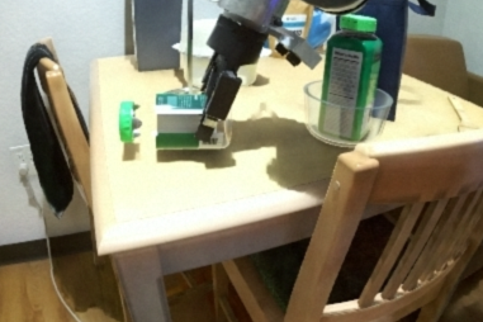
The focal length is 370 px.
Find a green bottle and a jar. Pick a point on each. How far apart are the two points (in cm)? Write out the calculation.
Green bottle: pixel (342, 84), depth ≈ 54.9 cm
Jar: pixel (151, 121), depth ≈ 47.0 cm
Gap in the image plane ≈ 27.6 cm
Depth gap = 54.9 - 47.0 = 7.9 cm
Straight-line distance = √(gap in the image plane² + depth gap²) = √(27.6² + 7.9²) = 28.7 cm
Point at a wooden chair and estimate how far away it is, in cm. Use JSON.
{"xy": [328, 307], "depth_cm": 53.7}
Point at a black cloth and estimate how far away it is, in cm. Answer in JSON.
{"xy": [53, 188], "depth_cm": 71.4}
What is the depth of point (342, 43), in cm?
52.7
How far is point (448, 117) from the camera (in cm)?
75.2
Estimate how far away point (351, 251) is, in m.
0.793
